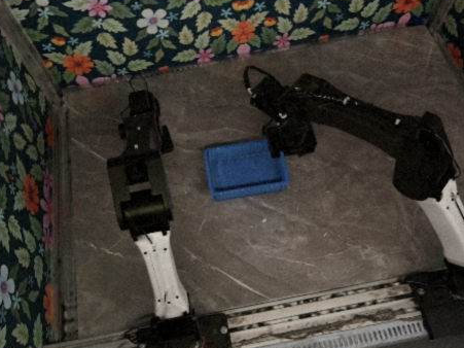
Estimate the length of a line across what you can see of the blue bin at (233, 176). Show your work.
Physical size ≈ 19.9 cm
Opposite edges: (206, 176), (285, 162)
Apparent size = √((285 − 206)² + (176 − 162)²) = 80 px
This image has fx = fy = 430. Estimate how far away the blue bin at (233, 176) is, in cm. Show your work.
Depth = focal length × physical size ÷ apparent size = 430 × 19.9 ÷ 80 = 107.0 cm
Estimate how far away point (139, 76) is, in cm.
135.4
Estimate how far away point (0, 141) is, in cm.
98.7
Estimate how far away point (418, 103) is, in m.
1.199
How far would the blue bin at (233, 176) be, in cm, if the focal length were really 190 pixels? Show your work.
Depth = focal length × physical size ÷ apparent size = 190 × 19.9 ÷ 80 = 47.3 cm
